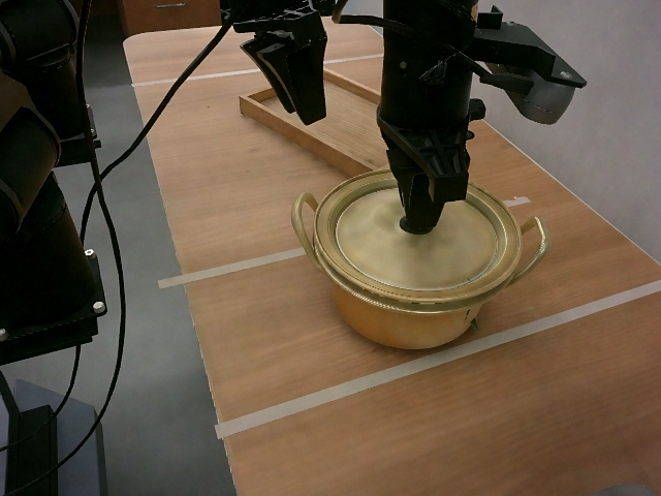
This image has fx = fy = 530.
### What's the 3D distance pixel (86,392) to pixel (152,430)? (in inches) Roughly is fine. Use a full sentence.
distance from pixel (86,392) to pixel (152,430) is roughly 8in

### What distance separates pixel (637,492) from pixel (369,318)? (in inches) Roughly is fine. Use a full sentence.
Pixel (637,492) and pixel (369,318) are 9in apart.

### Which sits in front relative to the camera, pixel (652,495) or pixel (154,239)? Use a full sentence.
Of pixel (652,495) and pixel (154,239), nearest the camera position is pixel (652,495).

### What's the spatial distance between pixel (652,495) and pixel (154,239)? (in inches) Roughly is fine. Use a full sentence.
From pixel (652,495) to pixel (154,239) it is 61in.

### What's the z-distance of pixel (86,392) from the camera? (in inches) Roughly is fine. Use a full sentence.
Along the camera's viewing axis, pixel (86,392) is 50in out.

